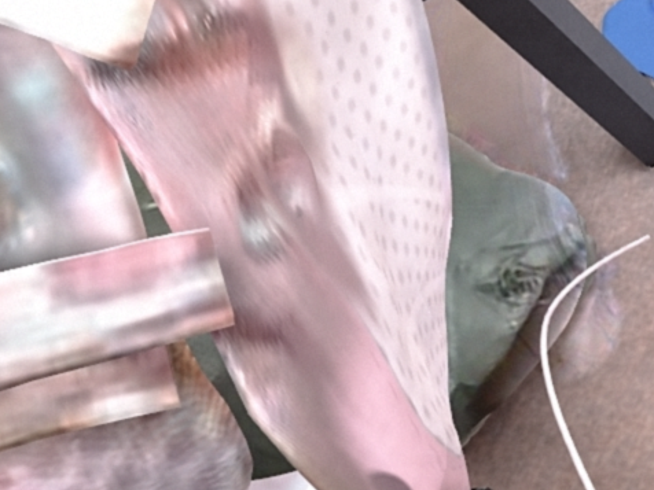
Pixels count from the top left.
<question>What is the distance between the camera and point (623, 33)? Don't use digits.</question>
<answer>eighty-four centimetres</answer>
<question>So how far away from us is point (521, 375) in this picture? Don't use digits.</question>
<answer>sixty-four centimetres</answer>
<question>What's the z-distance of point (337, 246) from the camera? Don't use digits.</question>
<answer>seven centimetres</answer>
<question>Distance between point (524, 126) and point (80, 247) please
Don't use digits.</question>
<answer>eighty-nine centimetres</answer>
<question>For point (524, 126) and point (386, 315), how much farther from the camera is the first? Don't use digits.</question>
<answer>eighty-three centimetres</answer>
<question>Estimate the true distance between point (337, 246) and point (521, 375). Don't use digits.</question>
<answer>sixty centimetres</answer>
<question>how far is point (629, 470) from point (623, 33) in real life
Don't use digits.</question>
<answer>forty-seven centimetres</answer>
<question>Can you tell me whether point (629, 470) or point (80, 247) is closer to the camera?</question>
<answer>point (80, 247)</answer>
